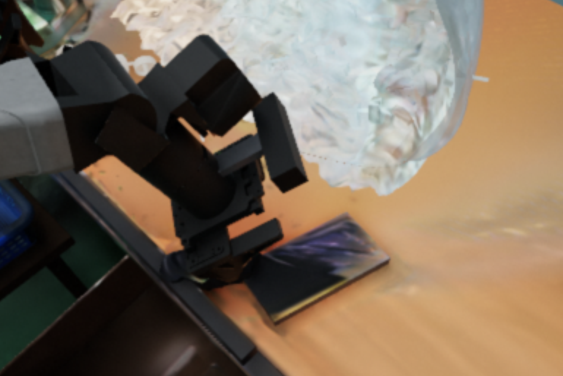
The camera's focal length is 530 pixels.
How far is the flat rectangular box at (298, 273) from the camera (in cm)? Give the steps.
Actual span ≈ 15.9 cm
Edge pixels: (254, 298), (368, 235)
Apparent span = sqrt((368 - 254)^2 + (298 - 235)^2) = 130 px
Depth = focal length * actual span / apparent span = 530 * 15.9 / 130 = 64.8 cm
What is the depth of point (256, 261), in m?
0.608
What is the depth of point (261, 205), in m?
0.490
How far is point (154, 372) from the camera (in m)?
0.825
